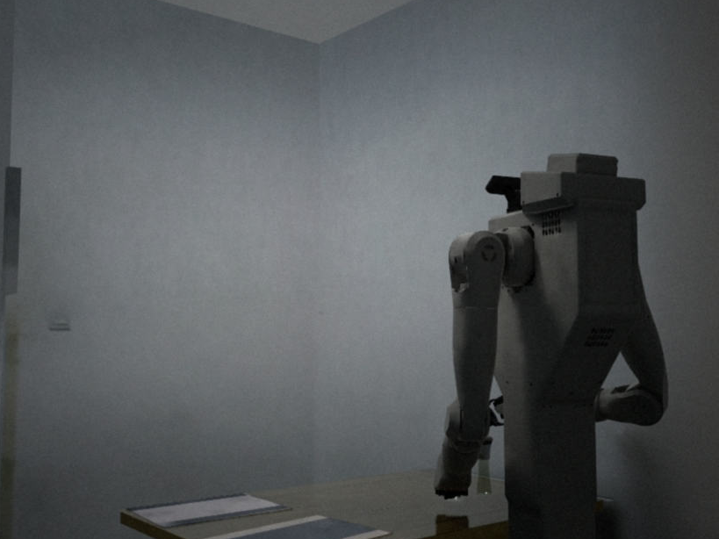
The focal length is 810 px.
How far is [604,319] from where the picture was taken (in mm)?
1978

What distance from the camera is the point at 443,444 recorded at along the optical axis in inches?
88.56

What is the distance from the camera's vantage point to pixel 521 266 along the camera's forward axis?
2097 millimetres

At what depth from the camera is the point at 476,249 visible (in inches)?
80.91

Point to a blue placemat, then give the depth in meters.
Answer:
(313,531), 2.235 meters

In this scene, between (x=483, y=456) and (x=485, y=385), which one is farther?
(x=483, y=456)

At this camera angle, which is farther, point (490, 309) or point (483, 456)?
point (483, 456)

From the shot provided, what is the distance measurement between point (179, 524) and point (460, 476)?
0.810 m

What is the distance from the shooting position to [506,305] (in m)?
2.207

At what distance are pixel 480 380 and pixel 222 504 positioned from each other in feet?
3.351

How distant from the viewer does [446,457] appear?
2.255m

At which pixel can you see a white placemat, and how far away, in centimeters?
[226,504], 257.8 centimeters

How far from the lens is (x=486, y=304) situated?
205.9 cm

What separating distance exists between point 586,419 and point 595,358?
18.4 centimetres

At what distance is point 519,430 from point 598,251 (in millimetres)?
515

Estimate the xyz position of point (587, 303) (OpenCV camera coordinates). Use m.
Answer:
(0.540, 0.080, 1.951)

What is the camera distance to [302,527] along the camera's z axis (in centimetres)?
228.4

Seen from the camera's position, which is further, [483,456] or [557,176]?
[483,456]

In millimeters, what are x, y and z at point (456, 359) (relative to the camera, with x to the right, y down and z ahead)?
(247, 228, 2075)

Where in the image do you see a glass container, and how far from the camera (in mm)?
(483, 461), 2748 mm
